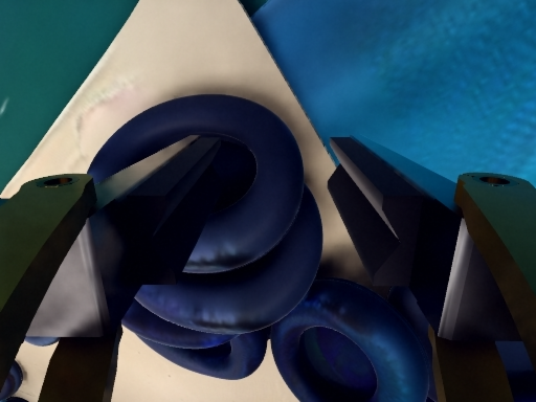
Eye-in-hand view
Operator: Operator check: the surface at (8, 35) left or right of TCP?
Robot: left
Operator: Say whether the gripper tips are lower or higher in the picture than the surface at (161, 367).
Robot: higher
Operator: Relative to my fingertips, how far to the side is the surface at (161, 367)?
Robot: left by 4.1 in
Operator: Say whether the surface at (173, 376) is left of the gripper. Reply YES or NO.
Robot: YES
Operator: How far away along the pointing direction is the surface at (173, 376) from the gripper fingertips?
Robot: 4.2 in
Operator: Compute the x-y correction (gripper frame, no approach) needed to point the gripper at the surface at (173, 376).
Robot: left by 3.7 in; down by 9.1 in
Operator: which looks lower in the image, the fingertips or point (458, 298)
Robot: point (458, 298)
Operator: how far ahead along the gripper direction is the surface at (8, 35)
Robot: 3.8 in
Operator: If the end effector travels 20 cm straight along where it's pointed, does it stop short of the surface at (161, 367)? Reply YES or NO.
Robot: NO
